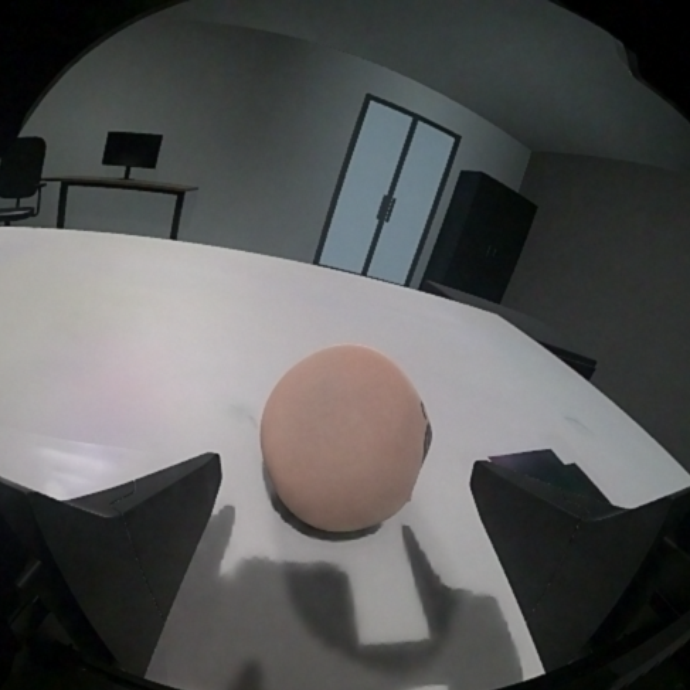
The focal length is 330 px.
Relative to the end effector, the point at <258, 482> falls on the left.
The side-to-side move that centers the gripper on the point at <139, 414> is 12.2 centimetres to the left.
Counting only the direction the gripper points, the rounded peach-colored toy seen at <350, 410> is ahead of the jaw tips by 2.0 centimetres.
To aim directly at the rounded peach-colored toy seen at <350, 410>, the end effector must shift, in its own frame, up.
